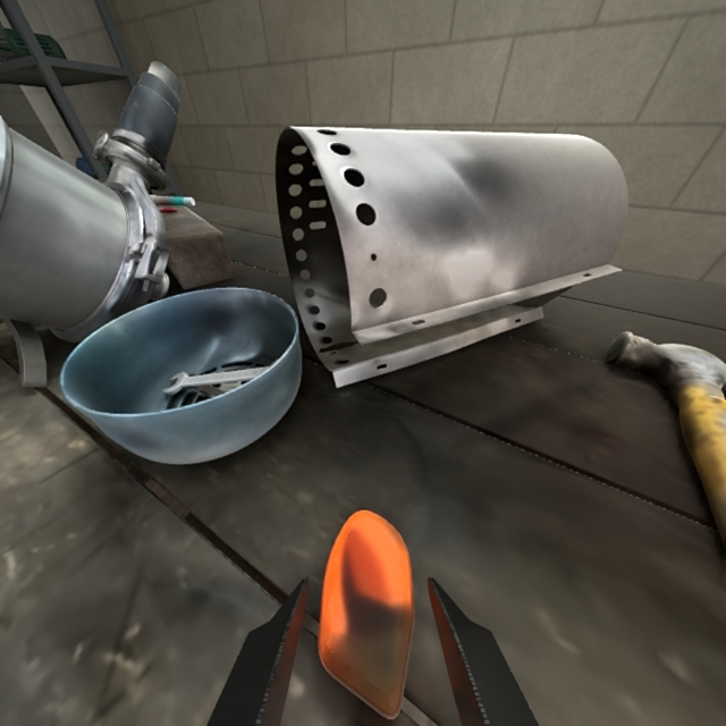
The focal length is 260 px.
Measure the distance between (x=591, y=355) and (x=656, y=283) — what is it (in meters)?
0.292

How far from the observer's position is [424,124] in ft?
3.301

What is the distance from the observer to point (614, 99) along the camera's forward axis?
2.509 ft

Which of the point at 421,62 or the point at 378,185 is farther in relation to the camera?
the point at 421,62

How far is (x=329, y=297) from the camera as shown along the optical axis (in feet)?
1.019

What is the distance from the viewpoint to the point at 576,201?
0.659 ft

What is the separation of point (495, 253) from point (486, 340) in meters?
0.133

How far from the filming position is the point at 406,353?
0.251 m

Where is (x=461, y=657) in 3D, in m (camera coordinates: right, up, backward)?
(0.030, -0.089, -0.079)

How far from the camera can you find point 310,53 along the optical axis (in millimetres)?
1055

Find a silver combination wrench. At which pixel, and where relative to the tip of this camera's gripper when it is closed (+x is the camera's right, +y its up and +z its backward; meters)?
[179,385], offset (-0.153, 0.084, -0.093)

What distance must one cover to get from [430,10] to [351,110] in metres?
0.380

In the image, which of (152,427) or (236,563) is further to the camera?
(236,563)

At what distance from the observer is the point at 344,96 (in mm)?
1082

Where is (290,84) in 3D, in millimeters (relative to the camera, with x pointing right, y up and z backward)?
(-319, 1234, -1151)

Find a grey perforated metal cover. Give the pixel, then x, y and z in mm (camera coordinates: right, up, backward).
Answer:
(429, 245), at (40, 71, -156)

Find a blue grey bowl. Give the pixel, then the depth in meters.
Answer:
[100,386], 0.175 meters

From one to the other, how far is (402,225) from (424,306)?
0.052 m

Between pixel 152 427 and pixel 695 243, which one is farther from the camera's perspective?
pixel 695 243

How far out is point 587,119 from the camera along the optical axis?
810mm
